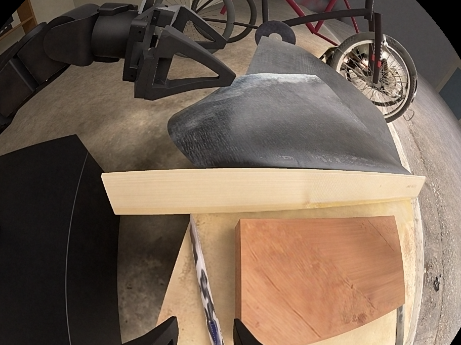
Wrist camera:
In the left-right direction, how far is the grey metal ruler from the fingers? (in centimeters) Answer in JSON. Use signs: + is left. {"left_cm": -24.7}
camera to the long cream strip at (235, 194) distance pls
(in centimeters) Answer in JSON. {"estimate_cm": 16.6}
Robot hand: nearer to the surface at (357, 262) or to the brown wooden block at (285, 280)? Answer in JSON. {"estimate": "brown wooden block"}
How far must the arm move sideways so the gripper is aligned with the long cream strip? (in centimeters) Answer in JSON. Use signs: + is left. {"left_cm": -2.2}
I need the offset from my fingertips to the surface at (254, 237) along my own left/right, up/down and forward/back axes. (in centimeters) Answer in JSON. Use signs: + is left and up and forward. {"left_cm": -3.5, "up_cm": 4.3, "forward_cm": 4.9}
